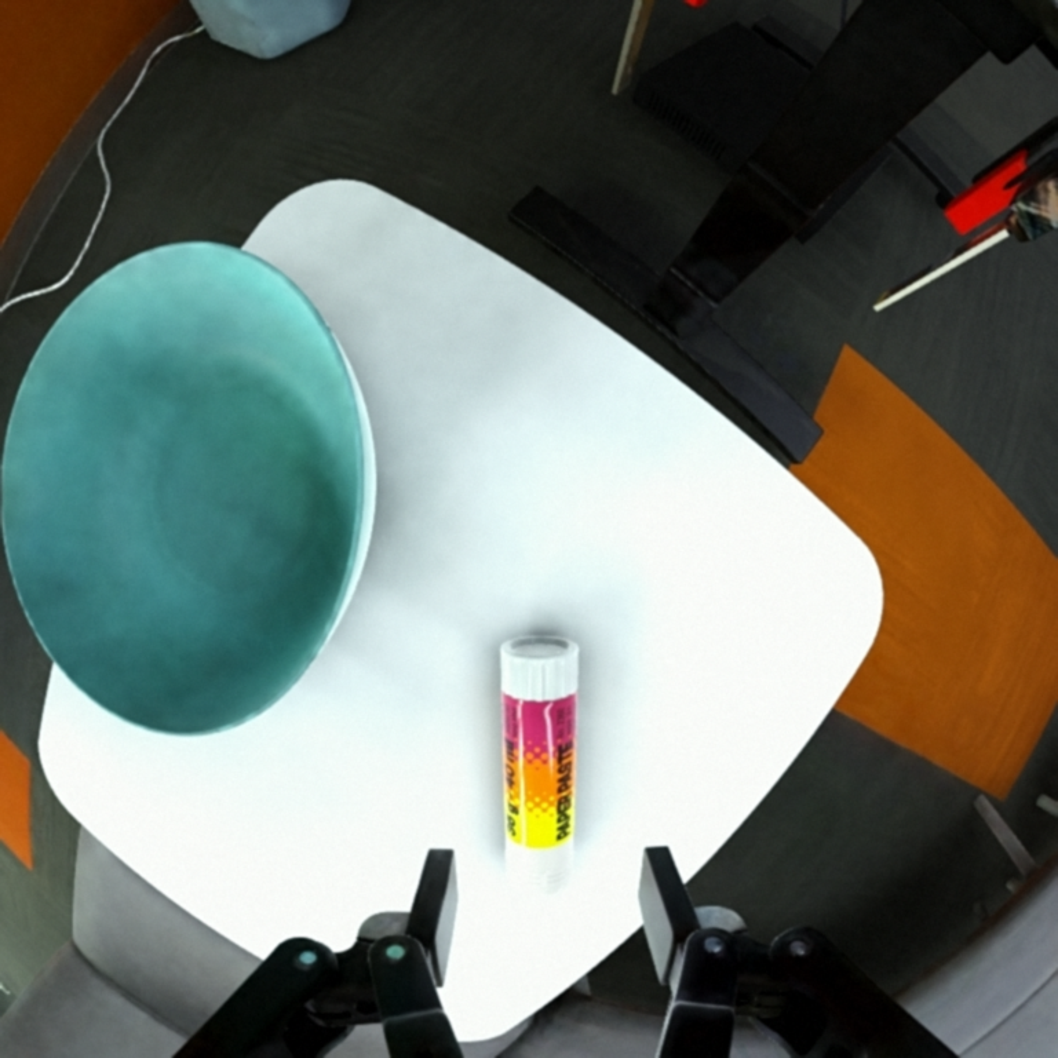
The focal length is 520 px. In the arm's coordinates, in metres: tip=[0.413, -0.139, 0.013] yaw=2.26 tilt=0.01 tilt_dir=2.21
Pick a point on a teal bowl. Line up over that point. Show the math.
Teal bowl: pixel (200, 455)
Spot straight below the gripper: (542, 778)
Offset right in the picture ≈ -0.151 m
Offset up in the picture ≈ 0.127 m
Picture right, in the arm's axes = (cos(yaw), sin(yaw)) = (cos(2.26), sin(2.26)) = (-0.636, 0.772)
Picture up, in the arm's axes = (-sin(yaw), cos(yaw)) = (-0.772, -0.636)
Move = offset right * picture right + offset up * picture up = -0.151 * (-0.636, 0.772) + 0.127 * (-0.772, -0.636) = (-0.002, -0.197) m
Target = tip + move = (0.413, -0.139) + (-0.002, -0.197) = (0.411, -0.336) m
Distance to move = sqrt((-0.002)^2 + (-0.197)^2) = 0.197 m
Lined up before moving (within 0.02 m)? 0.197 >= 0.02, so no
